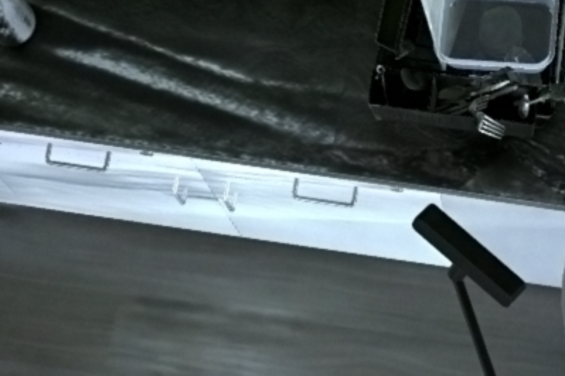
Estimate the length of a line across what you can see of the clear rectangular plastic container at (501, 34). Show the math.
Actual size: about 17.9 cm
Edges: (436, 20), (556, 28)
Size in pixels = sqrt((556 - 436)^2 + (28 - 20)^2) = 120 px
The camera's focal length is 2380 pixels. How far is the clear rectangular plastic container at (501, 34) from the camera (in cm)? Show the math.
Depth = focal length * actual size / size in pixels = 2380 * 17.9 / 120 = 355.0 cm
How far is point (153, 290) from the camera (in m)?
4.474
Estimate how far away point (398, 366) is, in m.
4.436
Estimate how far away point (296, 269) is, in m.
4.488
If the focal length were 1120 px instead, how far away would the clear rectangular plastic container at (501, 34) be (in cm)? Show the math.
Depth = focal length * actual size / size in pixels = 1120 * 17.9 / 120 = 167.1 cm
